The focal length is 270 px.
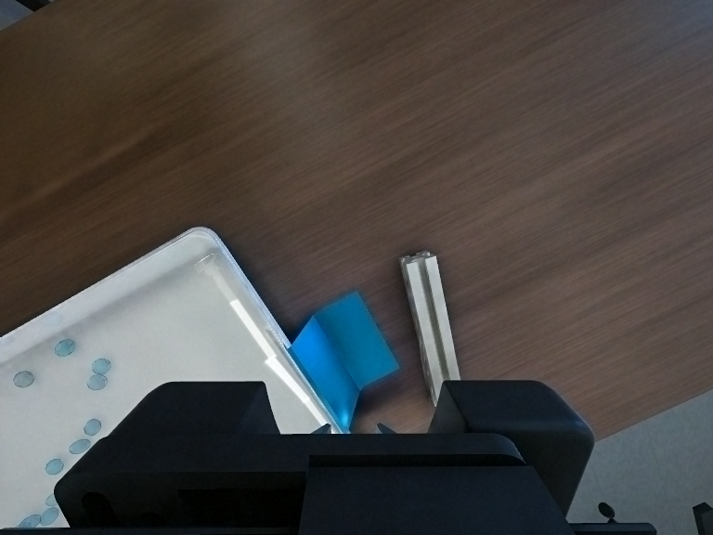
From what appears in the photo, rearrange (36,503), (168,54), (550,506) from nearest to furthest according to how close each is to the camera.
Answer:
(550,506) → (168,54) → (36,503)

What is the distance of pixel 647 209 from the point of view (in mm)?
191

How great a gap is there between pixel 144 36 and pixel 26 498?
1.117 feet

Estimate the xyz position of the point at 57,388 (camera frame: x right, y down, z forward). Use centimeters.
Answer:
(-21.0, 8.5, 18.7)

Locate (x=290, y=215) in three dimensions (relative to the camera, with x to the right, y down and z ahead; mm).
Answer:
(-43, -34, 173)

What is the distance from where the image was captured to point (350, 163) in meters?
0.168

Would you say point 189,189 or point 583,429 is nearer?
point 583,429

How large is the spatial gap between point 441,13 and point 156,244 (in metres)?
0.221

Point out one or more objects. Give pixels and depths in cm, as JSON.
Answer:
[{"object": "silver metal bar", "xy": [434, 318], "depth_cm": 18.0}]

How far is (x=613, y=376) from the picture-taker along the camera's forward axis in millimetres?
224

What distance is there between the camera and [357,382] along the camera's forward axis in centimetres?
20.4

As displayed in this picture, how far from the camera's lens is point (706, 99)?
0.577ft

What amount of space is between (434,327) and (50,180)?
0.254 m

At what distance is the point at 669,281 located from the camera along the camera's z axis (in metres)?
0.207

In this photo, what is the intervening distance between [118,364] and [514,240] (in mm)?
292

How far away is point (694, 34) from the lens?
0.166 metres

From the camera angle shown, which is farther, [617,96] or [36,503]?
[36,503]

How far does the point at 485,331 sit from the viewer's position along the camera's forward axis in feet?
0.671
